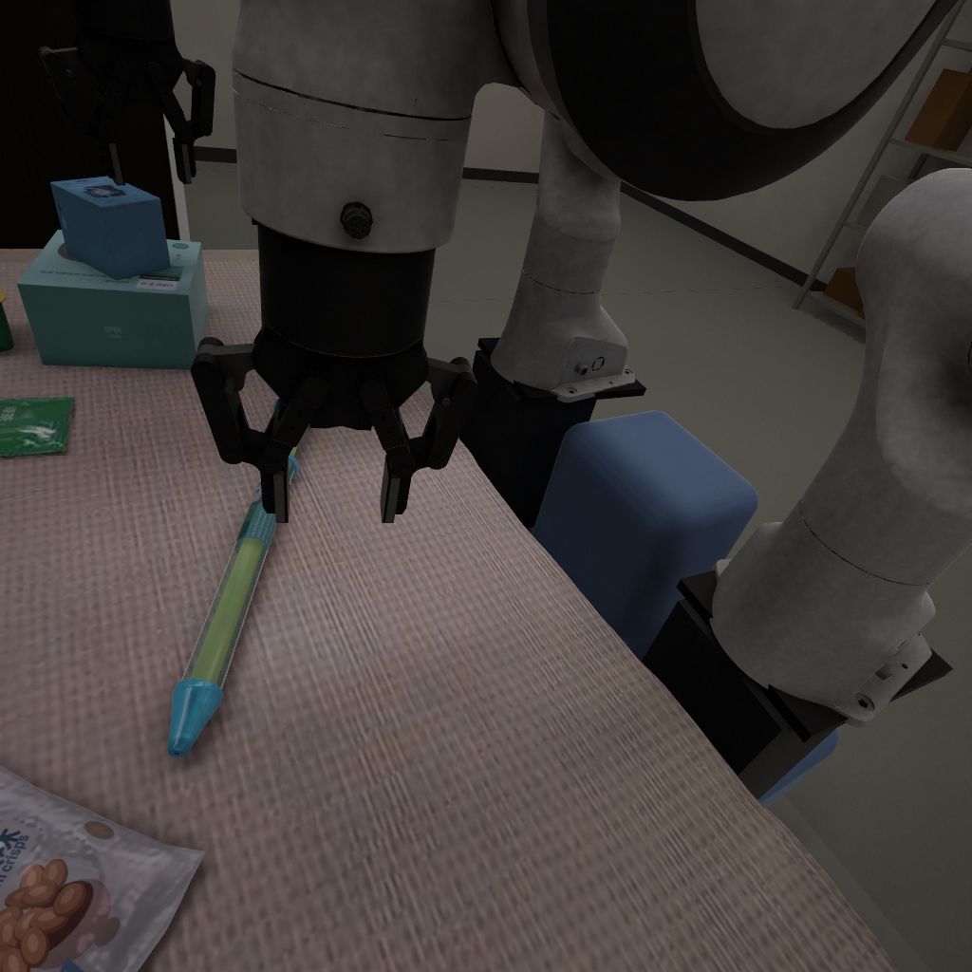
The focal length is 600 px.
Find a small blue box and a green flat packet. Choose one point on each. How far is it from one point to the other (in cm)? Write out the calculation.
Small blue box: at (106, 209), depth ≈ 62.1 cm
Green flat packet: at (38, 427), depth ≈ 59.2 cm
Gap across the image ≈ 23.5 cm
Depth gap = 62.1 - 59.2 = 2.9 cm
Distance = sqrt(gap across the image^2 + depth gap^2) = sqrt(23.5^2 + 2.9^2) = 23.7 cm
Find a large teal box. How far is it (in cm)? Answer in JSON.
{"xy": [113, 336], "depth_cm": 67.9}
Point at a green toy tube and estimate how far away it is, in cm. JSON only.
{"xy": [213, 650], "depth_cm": 42.1}
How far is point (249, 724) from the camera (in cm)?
41.4
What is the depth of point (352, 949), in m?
0.33
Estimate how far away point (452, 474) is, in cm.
66.8
